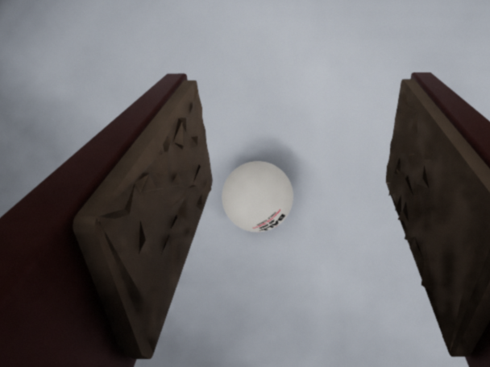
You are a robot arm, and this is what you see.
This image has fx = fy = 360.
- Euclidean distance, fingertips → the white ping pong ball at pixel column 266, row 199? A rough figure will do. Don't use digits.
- five inches
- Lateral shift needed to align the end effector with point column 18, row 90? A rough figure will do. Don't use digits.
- left by six inches
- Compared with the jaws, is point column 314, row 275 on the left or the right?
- right
